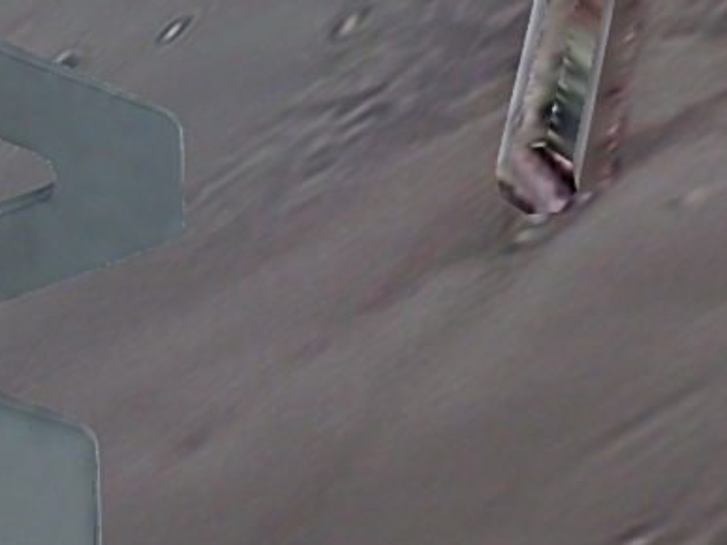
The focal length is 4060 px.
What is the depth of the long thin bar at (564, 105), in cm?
108.9
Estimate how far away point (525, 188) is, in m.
1.014
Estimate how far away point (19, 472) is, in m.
0.368
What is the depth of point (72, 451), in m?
0.369
